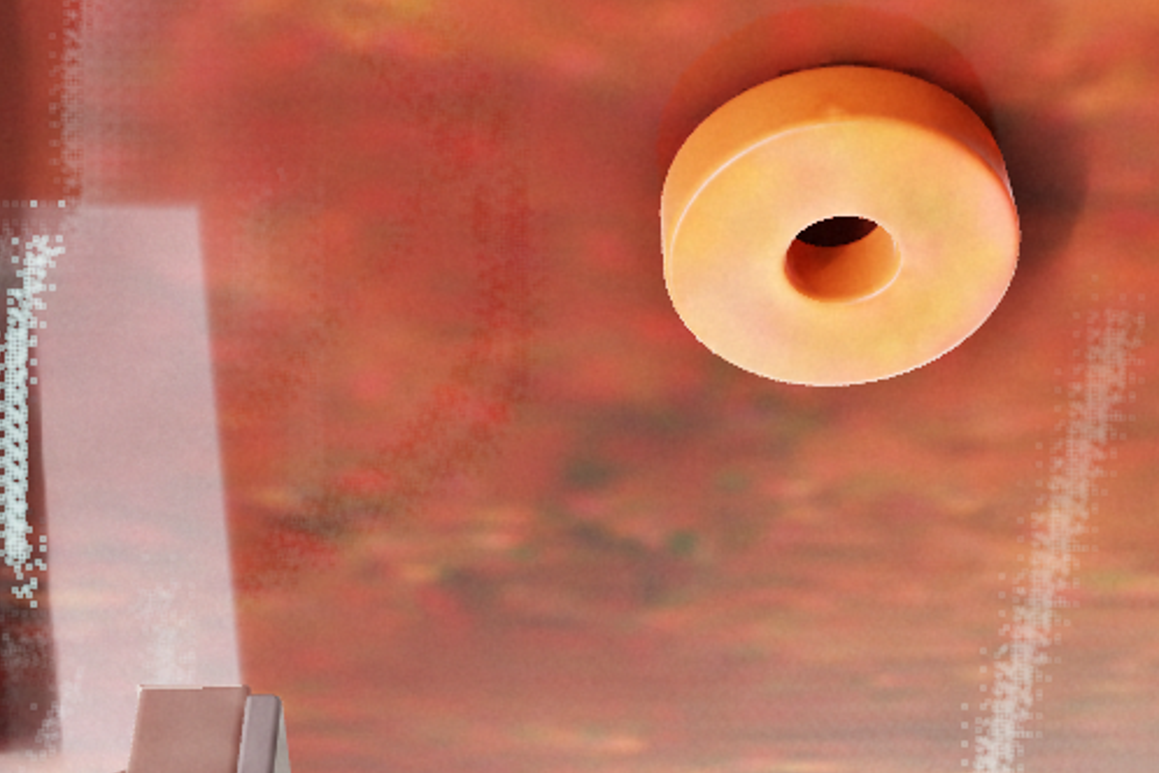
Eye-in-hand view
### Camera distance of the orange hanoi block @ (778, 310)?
Roughly 0.187 metres.

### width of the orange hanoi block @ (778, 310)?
Roughly 0.030 metres.

